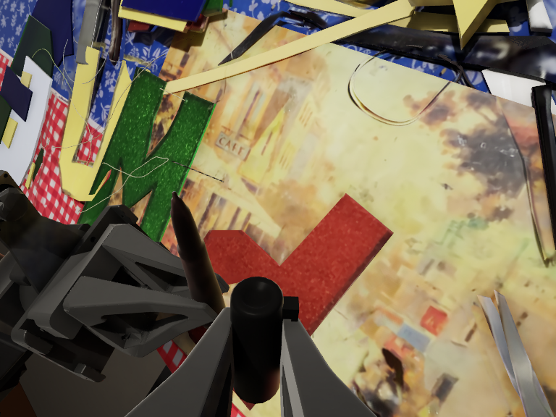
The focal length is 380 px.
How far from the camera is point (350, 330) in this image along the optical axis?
285 millimetres

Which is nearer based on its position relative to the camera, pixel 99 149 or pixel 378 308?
pixel 378 308

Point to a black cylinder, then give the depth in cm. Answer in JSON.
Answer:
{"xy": [260, 300], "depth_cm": 9.2}

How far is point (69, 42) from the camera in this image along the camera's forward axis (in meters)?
0.502

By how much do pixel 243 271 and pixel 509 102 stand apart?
0.237 m

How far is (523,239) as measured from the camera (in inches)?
9.22

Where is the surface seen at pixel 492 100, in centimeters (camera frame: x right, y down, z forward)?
(14.2, -7.2, 24.8)

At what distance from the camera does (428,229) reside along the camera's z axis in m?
0.262

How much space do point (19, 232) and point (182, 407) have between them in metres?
0.203

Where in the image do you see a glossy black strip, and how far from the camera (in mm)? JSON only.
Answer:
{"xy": [492, 53], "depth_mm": 249}

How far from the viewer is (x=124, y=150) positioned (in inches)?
16.72

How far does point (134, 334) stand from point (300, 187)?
0.545ft

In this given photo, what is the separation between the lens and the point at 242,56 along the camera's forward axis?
1.165ft

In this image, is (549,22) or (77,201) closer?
(549,22)

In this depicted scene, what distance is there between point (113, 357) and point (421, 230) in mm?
1576

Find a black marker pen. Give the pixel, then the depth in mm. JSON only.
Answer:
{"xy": [186, 230], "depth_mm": 157}

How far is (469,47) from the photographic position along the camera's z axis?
25.7 centimetres

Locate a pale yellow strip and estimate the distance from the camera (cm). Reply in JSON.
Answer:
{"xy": [404, 11], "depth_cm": 27.8}

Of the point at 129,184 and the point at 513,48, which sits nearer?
the point at 513,48

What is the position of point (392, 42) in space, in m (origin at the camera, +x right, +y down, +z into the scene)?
(0.086, -0.126, 0.284)

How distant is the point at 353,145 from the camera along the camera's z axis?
0.294 m
